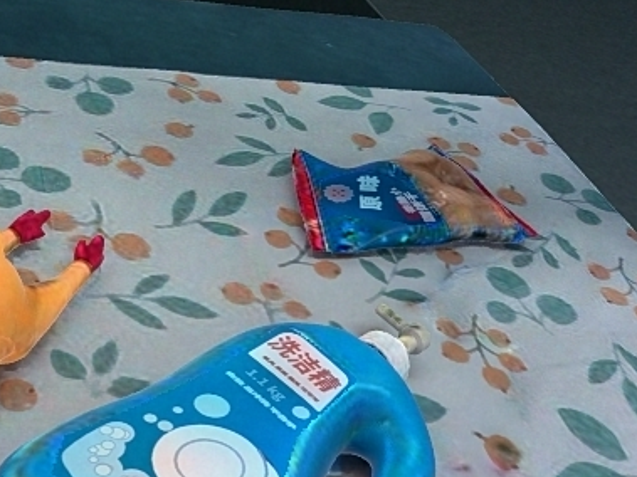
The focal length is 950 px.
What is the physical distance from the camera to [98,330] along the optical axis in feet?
1.816

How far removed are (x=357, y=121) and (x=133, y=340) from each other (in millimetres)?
383

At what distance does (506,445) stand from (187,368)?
21.3 cm

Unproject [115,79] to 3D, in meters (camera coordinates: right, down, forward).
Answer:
(-0.176, -0.138, 0.811)

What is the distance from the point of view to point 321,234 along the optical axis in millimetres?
687

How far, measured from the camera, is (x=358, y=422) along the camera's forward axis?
0.496 meters

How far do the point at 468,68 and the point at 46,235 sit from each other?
0.573 m

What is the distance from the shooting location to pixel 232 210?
698mm

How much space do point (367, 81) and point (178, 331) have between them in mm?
449

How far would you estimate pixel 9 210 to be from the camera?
0.621 m

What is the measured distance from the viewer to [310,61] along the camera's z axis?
0.952 meters

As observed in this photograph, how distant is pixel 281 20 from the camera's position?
1015 mm

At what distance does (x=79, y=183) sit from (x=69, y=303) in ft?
0.437

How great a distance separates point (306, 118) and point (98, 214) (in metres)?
0.262

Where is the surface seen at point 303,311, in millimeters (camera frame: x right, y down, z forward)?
(-10, 48, 624)

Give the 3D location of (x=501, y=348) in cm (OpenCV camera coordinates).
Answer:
(12.2, 7.5, 65.3)

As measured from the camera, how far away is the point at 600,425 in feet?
2.024

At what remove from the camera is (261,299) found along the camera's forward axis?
0.622 m
